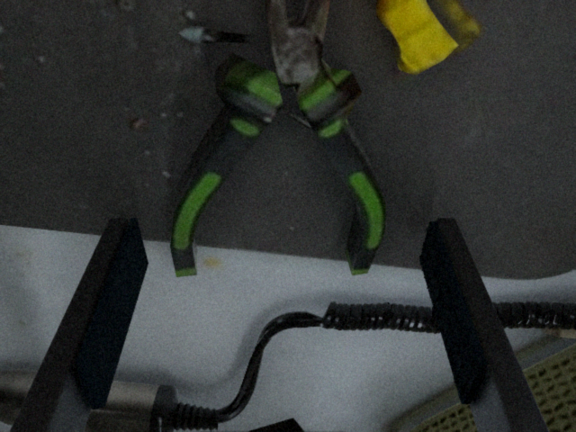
- Quick one: fingertip distance to the surface at 83,55?
- about 8.0 cm
- Relative to the hand, does the surface at 145,231 fall on the left or right?
- left
- sideways offset the surface at 76,40 vs gripper
- 5.6 cm left
